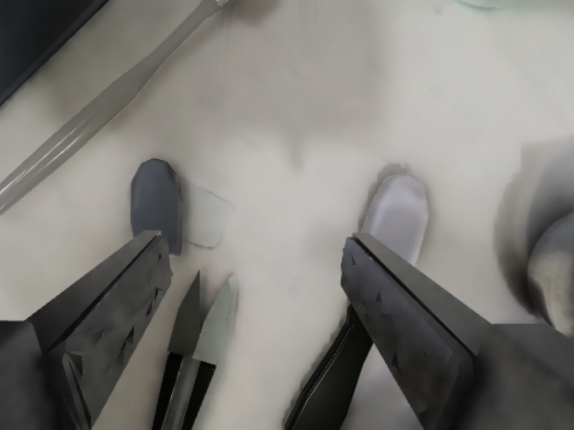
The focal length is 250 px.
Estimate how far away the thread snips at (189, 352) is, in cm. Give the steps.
Actual size ~ 2.6 cm
Endpoints: (167, 347), (217, 360)
Apparent size = sqrt((217 - 167)**2 + (360 - 347)**2) = 52 px
Distance from the camera = focal length * actual size / apparent size = 250 * 2.6 / 52 = 12.5 cm
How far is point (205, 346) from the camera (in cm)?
12.6
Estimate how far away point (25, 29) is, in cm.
11.8
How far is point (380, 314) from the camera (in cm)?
4.8
